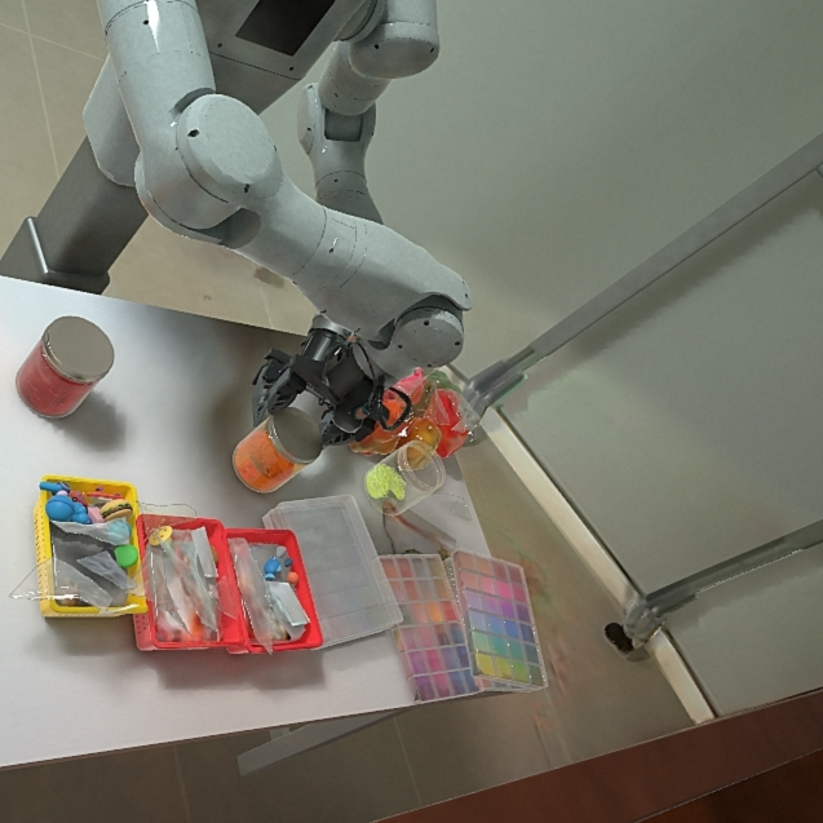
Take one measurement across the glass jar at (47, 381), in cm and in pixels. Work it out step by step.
True size ≈ 8.1 cm
Opposite edges: (23, 362), (78, 405)
Size in pixels = √((78 - 23)² + (405 - 362)²) = 70 px
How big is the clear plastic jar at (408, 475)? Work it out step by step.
True size ≈ 12.2 cm
Opposite edges: (370, 501), (437, 456)
Size in pixels = √((437 - 370)² + (501 - 456)²) = 81 px
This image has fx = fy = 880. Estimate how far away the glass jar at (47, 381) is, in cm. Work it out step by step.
Distance from the camera = focal length × true size / size in pixels = 880 × 8.1 / 70 = 101.8 cm
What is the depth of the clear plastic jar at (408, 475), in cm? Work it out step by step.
Distance from the camera = focal length × true size / size in pixels = 880 × 12.2 / 81 = 132.5 cm
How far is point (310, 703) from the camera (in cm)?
106.8
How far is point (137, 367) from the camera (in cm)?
118.0
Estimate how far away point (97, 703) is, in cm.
91.0
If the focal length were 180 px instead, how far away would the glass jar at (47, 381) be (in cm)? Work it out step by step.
Distance from the camera = focal length × true size / size in pixels = 180 × 8.1 / 70 = 20.8 cm
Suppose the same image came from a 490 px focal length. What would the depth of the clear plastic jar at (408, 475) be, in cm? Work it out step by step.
Distance from the camera = focal length × true size / size in pixels = 490 × 12.2 / 81 = 73.8 cm
